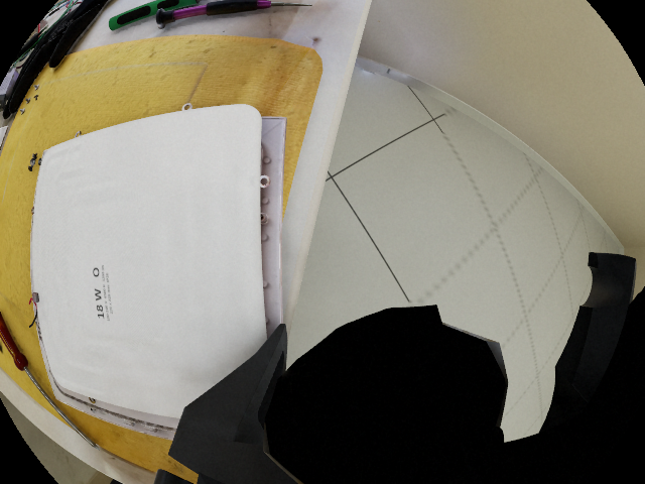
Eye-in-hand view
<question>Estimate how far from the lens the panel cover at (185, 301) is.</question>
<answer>11.4cm</answer>
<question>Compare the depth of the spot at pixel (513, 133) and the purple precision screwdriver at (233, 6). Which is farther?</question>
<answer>the spot at pixel (513, 133)</answer>
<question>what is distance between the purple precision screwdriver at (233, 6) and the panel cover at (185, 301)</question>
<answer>22.2cm</answer>
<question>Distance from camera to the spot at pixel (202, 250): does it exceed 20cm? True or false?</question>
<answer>false</answer>
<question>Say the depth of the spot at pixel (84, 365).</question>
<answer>9.7cm</answer>
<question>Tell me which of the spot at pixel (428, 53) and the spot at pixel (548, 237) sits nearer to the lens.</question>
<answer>the spot at pixel (428, 53)</answer>
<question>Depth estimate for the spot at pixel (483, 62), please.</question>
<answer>65.7cm</answer>
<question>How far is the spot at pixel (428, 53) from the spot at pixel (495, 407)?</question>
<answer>114.4cm</answer>
